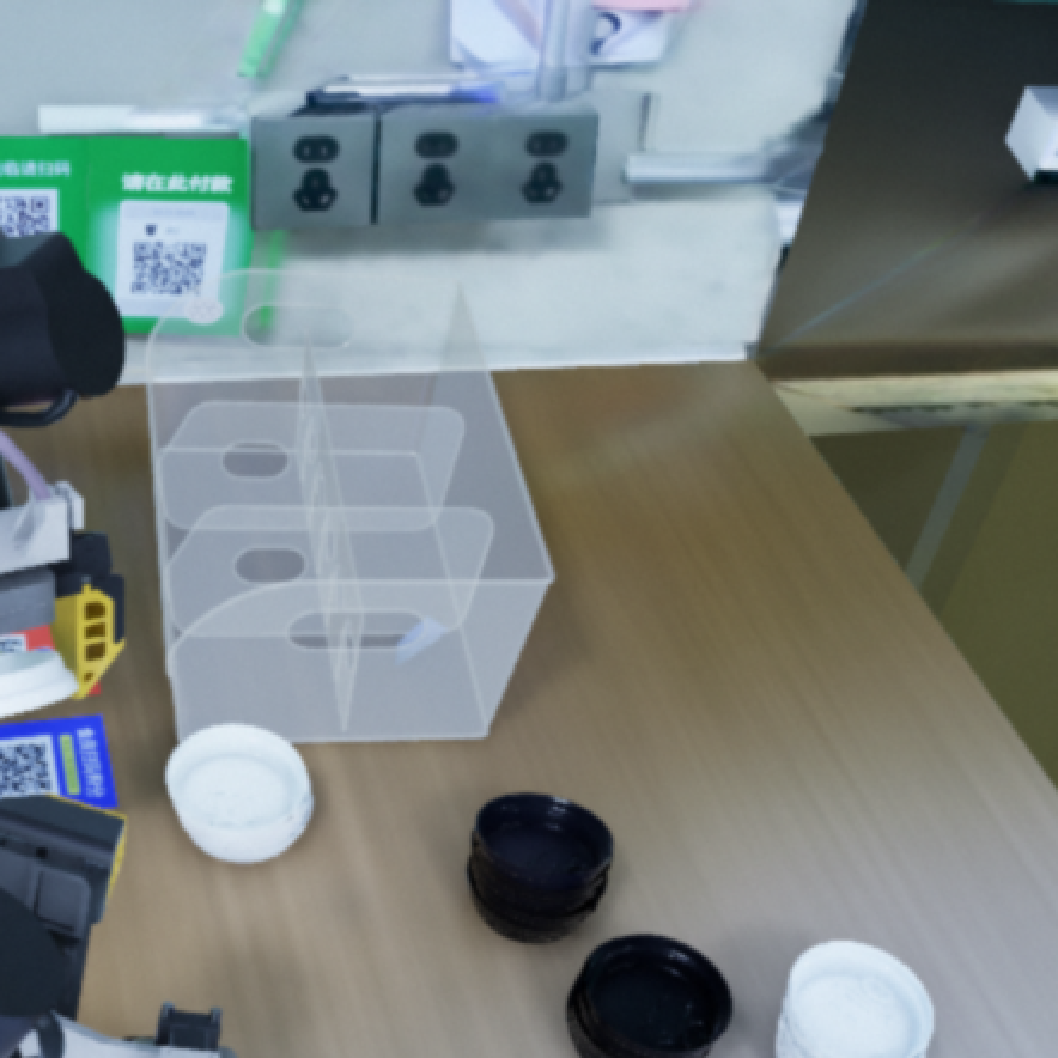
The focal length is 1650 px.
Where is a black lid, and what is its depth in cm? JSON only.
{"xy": [539, 855], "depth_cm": 97.3}
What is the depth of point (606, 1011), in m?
0.908
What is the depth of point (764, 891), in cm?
104.5
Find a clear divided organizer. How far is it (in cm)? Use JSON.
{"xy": [360, 542], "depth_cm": 109.0}
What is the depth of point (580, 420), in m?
1.390
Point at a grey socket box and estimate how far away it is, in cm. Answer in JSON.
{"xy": [403, 183], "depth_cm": 121.9}
